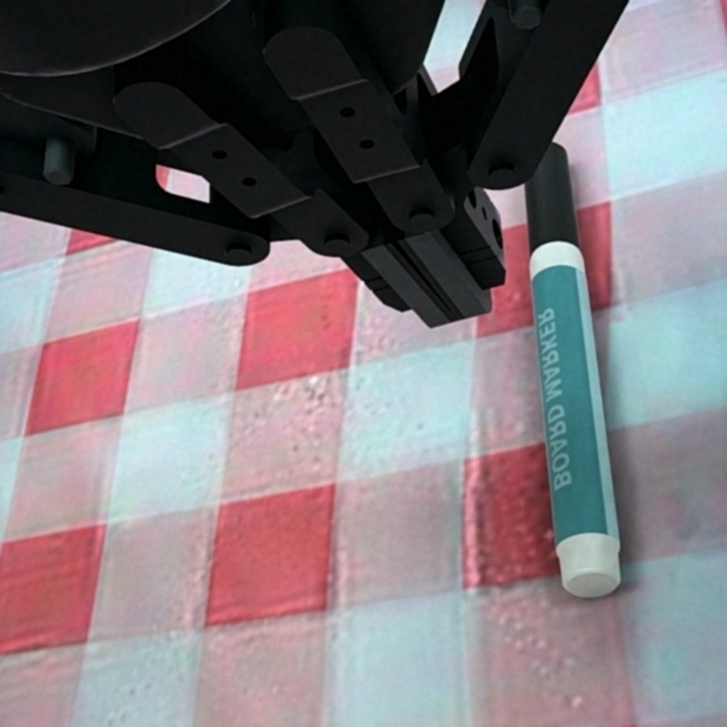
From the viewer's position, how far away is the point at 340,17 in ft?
0.687

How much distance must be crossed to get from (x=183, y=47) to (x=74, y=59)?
1.50 inches

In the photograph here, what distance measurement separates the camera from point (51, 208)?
0.253m

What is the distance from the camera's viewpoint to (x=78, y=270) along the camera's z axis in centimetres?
51.1

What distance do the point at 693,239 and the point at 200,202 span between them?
0.604 ft

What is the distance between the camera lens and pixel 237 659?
1.250 ft

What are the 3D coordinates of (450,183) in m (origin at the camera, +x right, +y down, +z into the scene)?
(0.016, -0.033, 0.260)

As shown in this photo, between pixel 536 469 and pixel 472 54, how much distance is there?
152 mm

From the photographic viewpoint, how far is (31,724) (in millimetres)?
398

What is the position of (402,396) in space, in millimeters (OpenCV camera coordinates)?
(11, 10, 410)

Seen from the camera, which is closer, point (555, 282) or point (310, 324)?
point (555, 282)

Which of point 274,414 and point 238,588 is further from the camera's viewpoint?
point 274,414

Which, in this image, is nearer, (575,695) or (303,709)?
(575,695)

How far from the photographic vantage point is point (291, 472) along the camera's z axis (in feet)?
1.349

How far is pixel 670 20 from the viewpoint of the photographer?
45.3 cm

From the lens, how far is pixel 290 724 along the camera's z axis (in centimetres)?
36.2

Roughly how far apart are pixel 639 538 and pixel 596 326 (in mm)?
70
